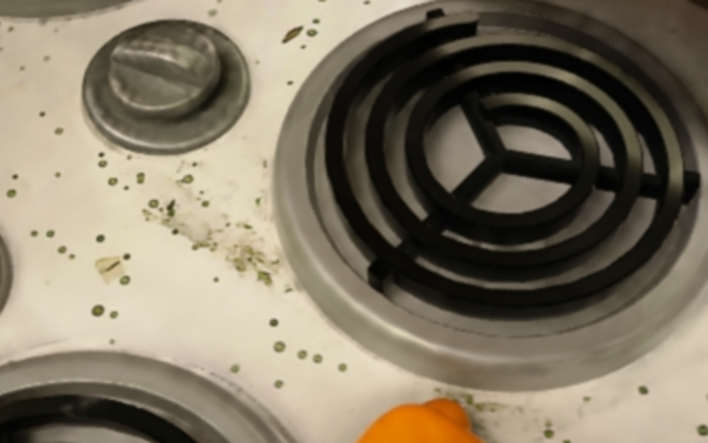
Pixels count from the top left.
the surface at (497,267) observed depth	21.5 cm
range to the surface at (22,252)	24.1 cm
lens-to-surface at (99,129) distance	26.0 cm
